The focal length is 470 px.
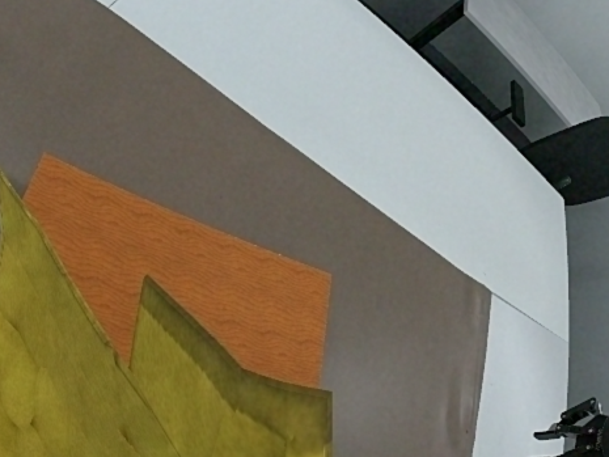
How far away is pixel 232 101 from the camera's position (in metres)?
0.872

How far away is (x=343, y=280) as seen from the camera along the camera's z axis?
2.950ft

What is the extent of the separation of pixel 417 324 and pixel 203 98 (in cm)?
63.6

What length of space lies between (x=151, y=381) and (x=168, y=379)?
1.8cm

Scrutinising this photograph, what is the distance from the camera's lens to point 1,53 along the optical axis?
2.062ft

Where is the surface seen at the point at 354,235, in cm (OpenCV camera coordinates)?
(10.2, 1.4, 95.2)

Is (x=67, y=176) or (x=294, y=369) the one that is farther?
(x=294, y=369)

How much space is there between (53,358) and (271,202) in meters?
0.551

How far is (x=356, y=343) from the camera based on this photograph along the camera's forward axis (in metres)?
0.867

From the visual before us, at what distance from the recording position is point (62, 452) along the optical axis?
37.0 centimetres

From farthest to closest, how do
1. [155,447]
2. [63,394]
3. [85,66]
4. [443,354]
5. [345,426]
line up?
[443,354], [345,426], [85,66], [63,394], [155,447]

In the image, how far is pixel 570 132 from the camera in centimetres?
157.3

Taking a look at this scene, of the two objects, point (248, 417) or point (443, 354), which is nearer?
point (248, 417)

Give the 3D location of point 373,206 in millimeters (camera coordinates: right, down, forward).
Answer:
(151, -48, 1005)

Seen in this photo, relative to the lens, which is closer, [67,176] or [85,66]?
[67,176]

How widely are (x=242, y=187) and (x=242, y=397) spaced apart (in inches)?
28.13

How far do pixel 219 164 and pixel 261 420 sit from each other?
724 mm

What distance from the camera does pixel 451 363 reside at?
99.2 cm

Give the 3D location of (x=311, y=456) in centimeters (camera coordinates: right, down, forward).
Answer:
(0.1, 6.2, 11.7)

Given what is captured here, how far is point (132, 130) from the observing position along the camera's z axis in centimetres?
74.2

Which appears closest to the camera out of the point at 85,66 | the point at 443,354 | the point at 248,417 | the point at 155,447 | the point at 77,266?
the point at 248,417

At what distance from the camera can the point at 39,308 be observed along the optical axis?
0.373 metres

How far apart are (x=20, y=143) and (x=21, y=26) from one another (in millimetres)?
229
